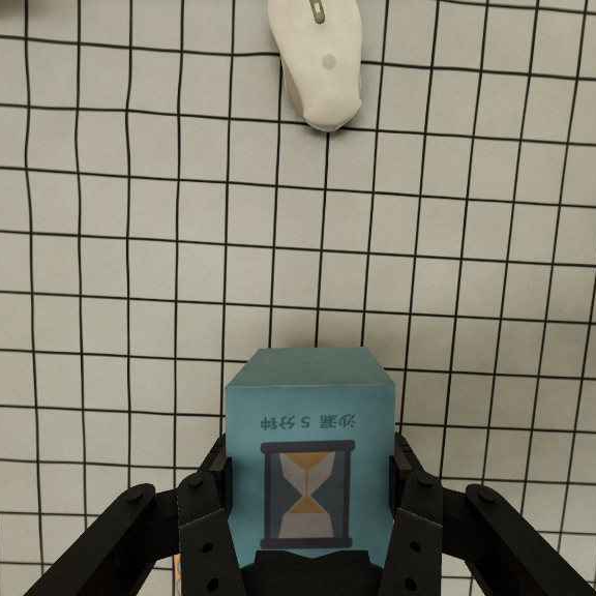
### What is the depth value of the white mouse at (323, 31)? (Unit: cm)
15.6

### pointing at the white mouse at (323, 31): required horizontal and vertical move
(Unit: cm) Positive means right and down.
(0.8, -24.2)

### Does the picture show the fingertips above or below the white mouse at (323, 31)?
below

